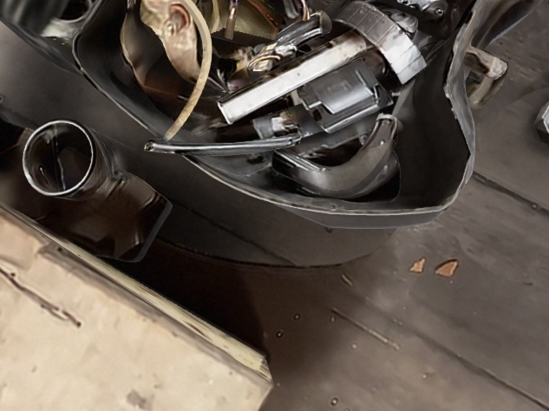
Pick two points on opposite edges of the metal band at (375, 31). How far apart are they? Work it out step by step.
Actual span ≈ 9.8 cm
Edge pixels: (344, 4), (419, 71)
Span in pixels = sqrt((419 - 344)^2 + (71 - 4)^2) = 101 px
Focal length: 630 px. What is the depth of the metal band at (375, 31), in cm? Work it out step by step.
Distance = focal length * actual span / span in pixels = 630 * 9.8 / 101 = 61.1 cm
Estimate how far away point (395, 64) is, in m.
0.56
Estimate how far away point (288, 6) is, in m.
0.65
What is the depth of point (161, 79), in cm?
63.9
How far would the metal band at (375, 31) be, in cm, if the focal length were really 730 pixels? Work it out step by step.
Distance = focal length * actual span / span in pixels = 730 * 9.8 / 101 = 70.8 cm
